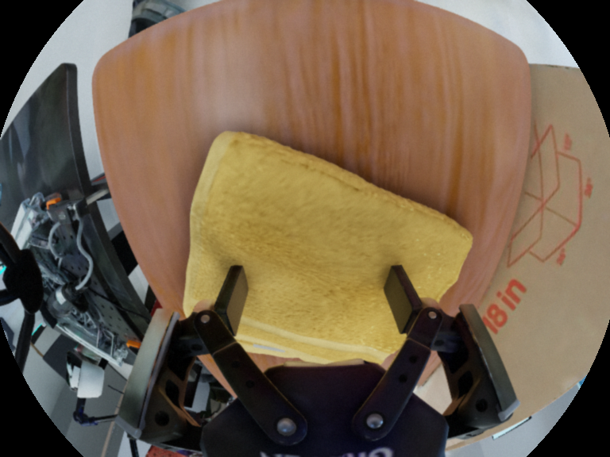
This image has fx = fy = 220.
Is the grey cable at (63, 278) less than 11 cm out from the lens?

no

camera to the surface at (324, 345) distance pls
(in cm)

Around 16.0 cm.

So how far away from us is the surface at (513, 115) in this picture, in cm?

It's about 9.4 cm away.

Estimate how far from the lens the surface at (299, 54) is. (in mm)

It's 87 mm away.

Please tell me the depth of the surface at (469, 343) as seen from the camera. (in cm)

6.6 cm.

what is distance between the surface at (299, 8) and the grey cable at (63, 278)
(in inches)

Looks like 17.8 in.

